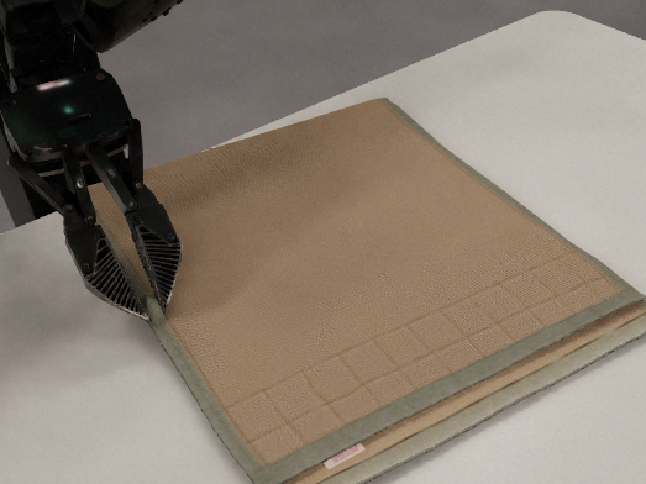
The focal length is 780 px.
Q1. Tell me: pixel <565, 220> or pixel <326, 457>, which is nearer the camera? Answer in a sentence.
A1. It's pixel <326, 457>.

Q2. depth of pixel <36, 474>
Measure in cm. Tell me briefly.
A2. 50.1cm.

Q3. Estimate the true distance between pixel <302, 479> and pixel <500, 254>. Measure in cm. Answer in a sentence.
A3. It comes to 26.2cm.

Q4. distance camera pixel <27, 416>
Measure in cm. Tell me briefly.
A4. About 54.0cm.

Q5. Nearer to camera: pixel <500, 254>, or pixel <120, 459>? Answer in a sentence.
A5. The closer one is pixel <120, 459>.

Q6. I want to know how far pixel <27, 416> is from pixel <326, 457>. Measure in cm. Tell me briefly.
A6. Roughly 20.9cm in a straight line.

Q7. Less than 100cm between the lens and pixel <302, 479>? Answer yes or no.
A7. yes

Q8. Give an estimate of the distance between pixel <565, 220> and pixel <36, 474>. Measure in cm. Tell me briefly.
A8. 46.6cm or so.

